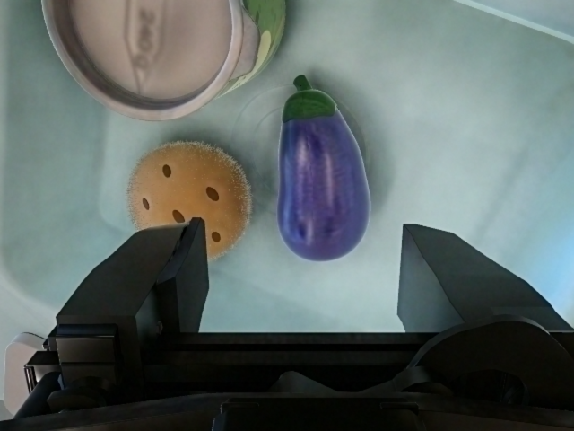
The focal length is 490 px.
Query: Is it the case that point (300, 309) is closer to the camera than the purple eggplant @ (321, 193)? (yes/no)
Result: no
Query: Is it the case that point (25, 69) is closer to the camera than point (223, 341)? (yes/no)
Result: no
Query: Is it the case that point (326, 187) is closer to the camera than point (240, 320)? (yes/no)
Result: yes
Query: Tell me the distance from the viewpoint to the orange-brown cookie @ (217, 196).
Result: 0.207 m
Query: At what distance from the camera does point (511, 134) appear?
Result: 0.198 m
